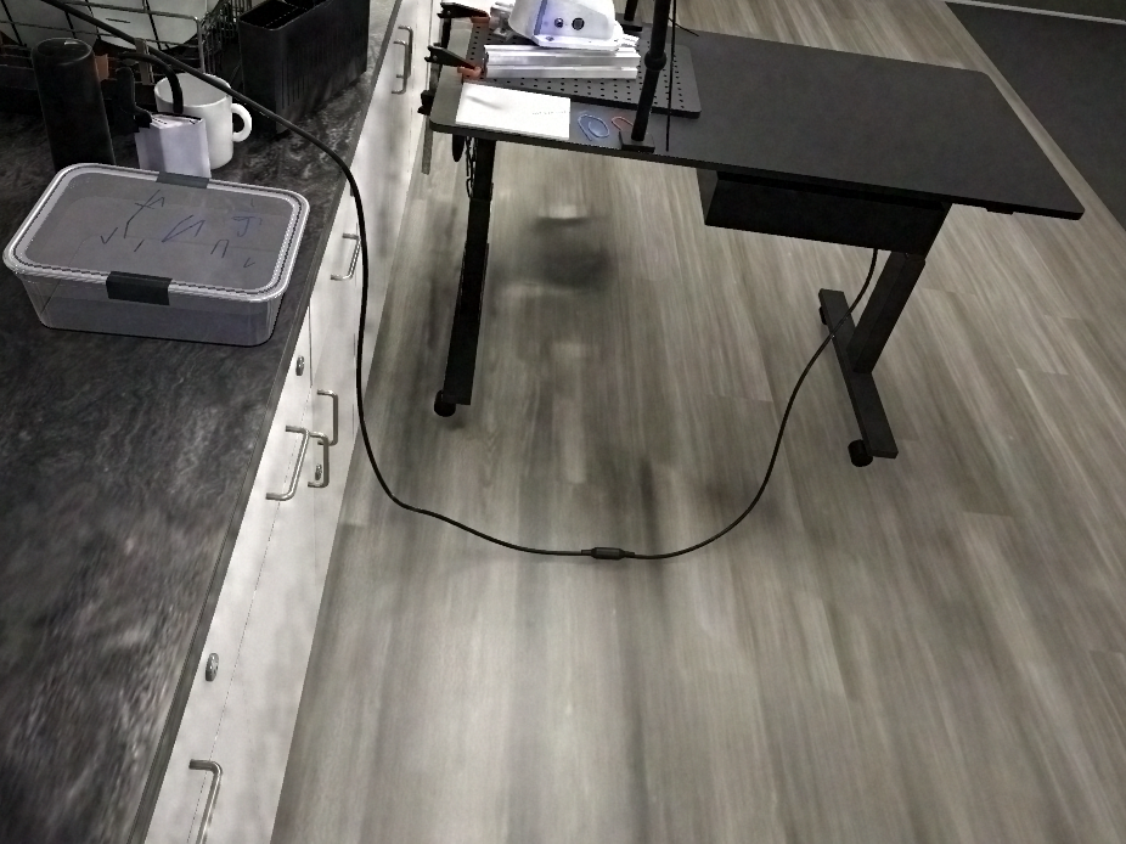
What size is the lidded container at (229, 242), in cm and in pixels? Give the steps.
Physical span ≈ 26.9 cm
Opposite edges: (12, 238), (291, 273)
Span in pixels = √((291 − 12)² + (273 − 238)²) = 281 px
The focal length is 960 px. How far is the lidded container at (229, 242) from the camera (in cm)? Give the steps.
Depth = focal length × physical span / span in pixels = 960 × 26.9 / 281 = 91.9 cm
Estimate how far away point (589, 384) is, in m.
2.33
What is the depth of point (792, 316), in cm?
264.6
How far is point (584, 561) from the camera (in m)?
1.93
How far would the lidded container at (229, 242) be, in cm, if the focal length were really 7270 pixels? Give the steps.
Depth = focal length × physical span / span in pixels = 7270 × 26.9 / 281 = 696.0 cm
